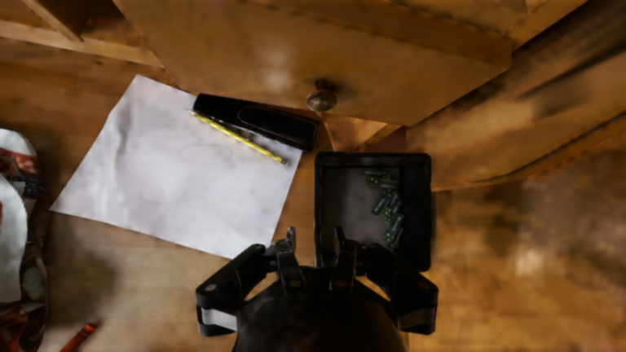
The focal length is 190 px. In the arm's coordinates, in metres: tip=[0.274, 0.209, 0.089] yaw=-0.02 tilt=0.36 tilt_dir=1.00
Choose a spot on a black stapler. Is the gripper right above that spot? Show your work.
Black stapler: at (307, 128)
Spot straight below the gripper: (302, 226)
Gap right in the picture ~ 0.002 m
Gap up in the picture ~ 0.153 m
Picture right, in the arm's axes = (cos(yaw), sin(yaw)) = (cos(-0.02), sin(-0.02)) = (1.000, -0.020)
Picture up, in the arm's axes = (-sin(yaw), cos(yaw)) = (0.020, 1.000)
Move = gap right * picture right + gap up * picture up = 0.002 * (1.000, -0.020) + 0.153 * (0.020, 1.000) = (0.005, 0.153) m
New position = tip + move = (0.274, 0.209) + (0.005, 0.153) = (0.279, 0.362) m
Distance to move = sqrt(0.005**2 + 0.153**2) = 0.153 m
Lined up (within 0.02 m)? 0.153 >= 0.02, so no
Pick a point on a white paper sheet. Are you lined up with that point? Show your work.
White paper sheet: at (151, 155)
Spot straight below the gripper: (302, 226)
Gap right in the picture ~ -0.225 m
Gap up in the picture ~ 0.106 m
Picture right, in the arm's axes = (cos(yaw), sin(yaw)) = (cos(-0.02), sin(-0.02)) = (1.000, -0.020)
Picture up, in the arm's axes = (-sin(yaw), cos(yaw)) = (0.020, 1.000)
Move = gap right * picture right + gap up * picture up = -0.225 * (1.000, -0.020) + 0.106 * (0.020, 1.000) = (-0.223, 0.111) m
New position = tip + move = (0.274, 0.209) + (-0.223, 0.111) = (0.051, 0.320) m
Distance to move = sqrt((-0.223)**2 + 0.111**2) = 0.249 m
Lined up (within 0.02 m)? 0.249 >= 0.02, so no
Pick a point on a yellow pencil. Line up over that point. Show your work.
Yellow pencil: at (230, 132)
Spot straight below the gripper: (302, 226)
Gap right in the picture ~ -0.117 m
Gap up in the picture ~ 0.147 m
Picture right, in the arm's axes = (cos(yaw), sin(yaw)) = (cos(-0.02), sin(-0.02)) = (1.000, -0.020)
Picture up, in the arm's axes = (-sin(yaw), cos(yaw)) = (0.020, 1.000)
Move = gap right * picture right + gap up * picture up = -0.117 * (1.000, -0.020) + 0.147 * (0.020, 1.000) = (-0.114, 0.149) m
New position = tip + move = (0.274, 0.209) + (-0.114, 0.149) = (0.160, 0.358) m
Distance to move = sqrt((-0.114)**2 + 0.149**2) = 0.188 m
Lined up to begin with (within 0.02 m)? 0.188 >= 0.02, so no
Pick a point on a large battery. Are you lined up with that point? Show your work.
Large battery: at (386, 198)
Spot straight below the gripper: (302, 226)
Gap right in the picture ~ 0.128 m
Gap up in the picture ~ 0.045 m
Picture right, in the arm's axes = (cos(yaw), sin(yaw)) = (cos(-0.02), sin(-0.02)) = (1.000, -0.020)
Picture up, in the arm's axes = (-sin(yaw), cos(yaw)) = (0.020, 1.000)
Move = gap right * picture right + gap up * picture up = 0.128 * (1.000, -0.020) + 0.045 * (0.020, 1.000) = (0.129, 0.042) m
New position = tip + move = (0.274, 0.209) + (0.129, 0.042) = (0.403, 0.251) m
Distance to move = sqrt(0.129**2 + 0.042**2) = 0.136 m
Lined up (within 0.02 m)? 0.136 >= 0.02, so no
